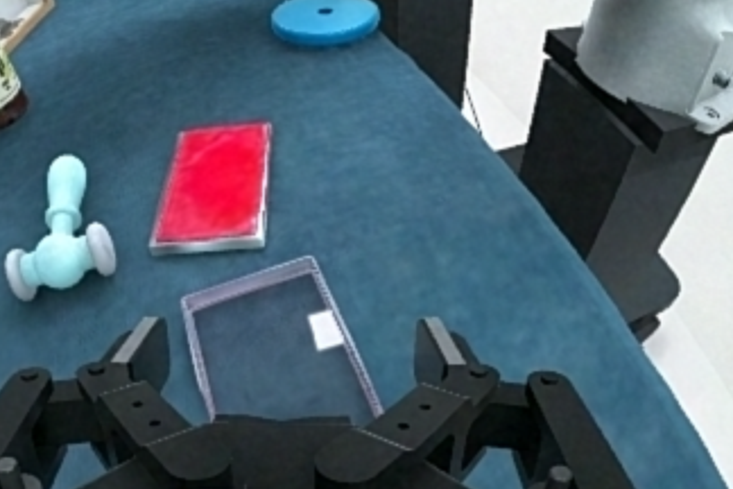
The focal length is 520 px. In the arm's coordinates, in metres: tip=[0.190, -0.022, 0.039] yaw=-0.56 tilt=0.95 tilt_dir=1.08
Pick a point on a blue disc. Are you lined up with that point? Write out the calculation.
Blue disc: at (304, 14)
Spot straight below the gripper: (314, 426)
Gap right in the picture ≈ -0.007 m
Gap up in the picture ≈ 0.426 m
Picture right, in the arm's axes = (cos(yaw), sin(yaw)) = (cos(-0.56), sin(-0.56)) = (0.847, -0.531)
Picture up, in the arm's axes = (-sin(yaw), cos(yaw)) = (0.531, 0.847)
Move = gap right · picture right + gap up · picture up = -0.007 · (0.847, -0.531) + 0.426 · (0.531, 0.847) = (0.220, 0.365) m
Target = tip + move = (0.190, -0.022) + (0.220, 0.365) = (0.410, 0.343) m
Length of the move = √(0.220² + 0.365²) = 0.426 m
Lined up (within 0.02 m)? 0.426 ≥ 0.02, so no
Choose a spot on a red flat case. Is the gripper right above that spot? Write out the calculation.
Red flat case: at (225, 202)
Spot straight below the gripper: (314, 426)
Gap right in the picture ≈ -0.059 m
Gap up in the picture ≈ 0.155 m
Picture right, in the arm's axes = (cos(yaw), sin(yaw)) = (cos(-0.56), sin(-0.56)) = (0.847, -0.531)
Picture up, in the arm's axes = (-sin(yaw), cos(yaw)) = (0.531, 0.847)
Move = gap right · picture right + gap up · picture up = -0.059 · (0.847, -0.531) + 0.155 · (0.531, 0.847) = (0.032, 0.163) m
Target = tip + move = (0.190, -0.022) + (0.032, 0.163) = (0.222, 0.141) m
Length of the move = √(0.032² + 0.163²) = 0.166 m
Lined up (within 0.02 m)? 0.166 ≥ 0.02, so no
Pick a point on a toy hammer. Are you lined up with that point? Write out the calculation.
Toy hammer: at (30, 270)
Spot straight below the gripper: (314, 426)
Gap right in the picture ≈ -0.182 m
Gap up in the picture ≈ 0.092 m
Picture right, in the arm's axes = (cos(yaw), sin(yaw)) = (cos(-0.56), sin(-0.56)) = (0.847, -0.531)
Picture up, in the arm's axes = (-sin(yaw), cos(yaw)) = (0.531, 0.847)
Move = gap right · picture right + gap up · picture up = -0.182 · (0.847, -0.531) + 0.092 · (0.531, 0.847) = (-0.105, 0.175) m
Target = tip + move = (0.190, -0.022) + (-0.105, 0.175) = (0.085, 0.153) m
Length of the move = √((-0.105)² + 0.175²) = 0.204 m
Lined up (within 0.02 m)? 0.204 ≥ 0.02, so no
